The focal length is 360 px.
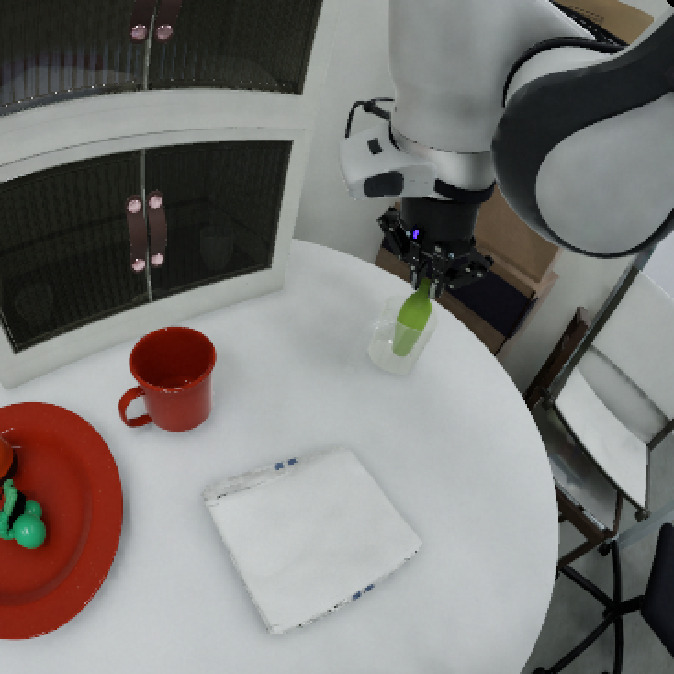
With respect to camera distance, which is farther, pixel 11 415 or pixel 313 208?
pixel 313 208

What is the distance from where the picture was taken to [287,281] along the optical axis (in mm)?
618

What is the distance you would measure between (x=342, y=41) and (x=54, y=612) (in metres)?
1.07

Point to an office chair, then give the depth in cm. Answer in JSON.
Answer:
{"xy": [671, 550], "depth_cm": 65.7}

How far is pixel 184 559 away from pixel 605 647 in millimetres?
1685

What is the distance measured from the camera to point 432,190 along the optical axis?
24.9cm

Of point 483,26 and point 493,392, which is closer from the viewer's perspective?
point 483,26

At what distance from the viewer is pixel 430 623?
25.3cm

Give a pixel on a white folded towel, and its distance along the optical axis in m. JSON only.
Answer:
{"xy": [296, 537], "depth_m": 0.282}

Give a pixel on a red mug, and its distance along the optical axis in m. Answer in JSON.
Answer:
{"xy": [190, 353], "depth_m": 0.371}

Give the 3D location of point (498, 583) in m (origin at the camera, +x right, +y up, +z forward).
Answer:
(0.183, -0.258, 0.295)

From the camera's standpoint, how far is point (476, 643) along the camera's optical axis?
239 mm

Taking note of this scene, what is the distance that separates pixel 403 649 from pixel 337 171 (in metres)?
1.01

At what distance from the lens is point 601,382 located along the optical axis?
1.00 meters

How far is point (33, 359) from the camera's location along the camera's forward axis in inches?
12.80

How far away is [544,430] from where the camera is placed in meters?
0.94

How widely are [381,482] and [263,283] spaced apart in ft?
1.14

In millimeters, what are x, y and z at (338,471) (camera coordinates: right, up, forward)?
(3, -135, 344)

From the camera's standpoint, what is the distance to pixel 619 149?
0.09 meters
